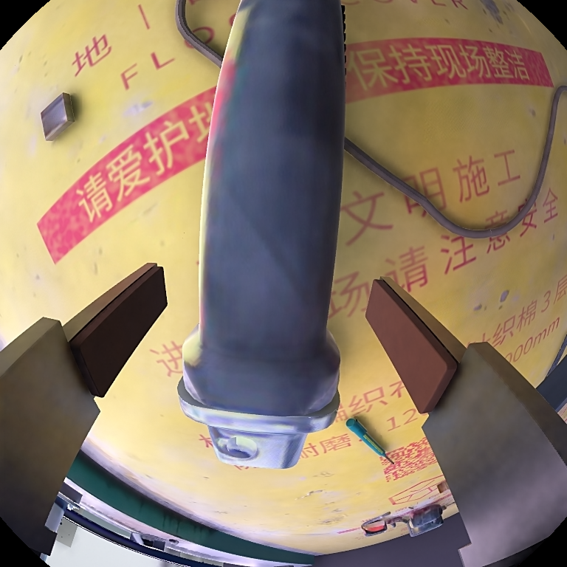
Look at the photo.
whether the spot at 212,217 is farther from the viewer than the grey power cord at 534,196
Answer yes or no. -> No
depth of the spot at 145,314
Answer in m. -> 0.066 m
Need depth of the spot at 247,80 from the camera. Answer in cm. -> 6.7 cm
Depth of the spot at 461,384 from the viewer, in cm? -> 3.9 cm
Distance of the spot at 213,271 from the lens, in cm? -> 8.6 cm
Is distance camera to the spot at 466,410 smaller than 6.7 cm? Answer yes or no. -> Yes
